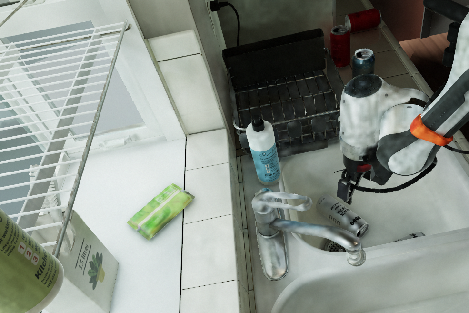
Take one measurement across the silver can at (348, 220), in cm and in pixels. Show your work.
Real size ≈ 16.2 cm
Endpoints: (318, 199), (365, 233)
Apparent size = √((365 - 318)² + (233 - 199)²) = 58 px
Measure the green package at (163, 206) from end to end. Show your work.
Real size ≈ 13.2 cm
Endpoints: (137, 231), (183, 189)
Apparent size = √((183 - 137)² + (231 - 189)²) = 62 px
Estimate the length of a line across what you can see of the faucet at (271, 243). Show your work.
Real size ≈ 14.0 cm
Endpoints: (267, 213), (277, 280)
Apparent size = √((277 - 267)² + (280 - 213)²) = 68 px
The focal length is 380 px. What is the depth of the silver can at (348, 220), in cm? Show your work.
Depth = focal length · real size / apparent size = 380 · 16.2 / 58 = 106.1 cm
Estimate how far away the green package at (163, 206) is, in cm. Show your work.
Depth = focal length · real size / apparent size = 380 · 13.2 / 62 = 80.9 cm
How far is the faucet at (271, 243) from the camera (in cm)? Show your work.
Depth = focal length · real size / apparent size = 380 · 14.0 / 68 = 78.2 cm
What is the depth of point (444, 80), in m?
2.62
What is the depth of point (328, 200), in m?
1.10
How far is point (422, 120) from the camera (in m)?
0.63
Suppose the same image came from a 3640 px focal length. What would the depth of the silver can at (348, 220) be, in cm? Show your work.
Depth = focal length · real size / apparent size = 3640 · 16.2 / 58 = 1016.7 cm
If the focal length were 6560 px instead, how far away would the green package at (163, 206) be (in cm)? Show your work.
Depth = focal length · real size / apparent size = 6560 · 13.2 / 62 = 1396.6 cm
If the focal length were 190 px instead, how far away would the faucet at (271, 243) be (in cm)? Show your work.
Depth = focal length · real size / apparent size = 190 · 14.0 / 68 = 39.1 cm
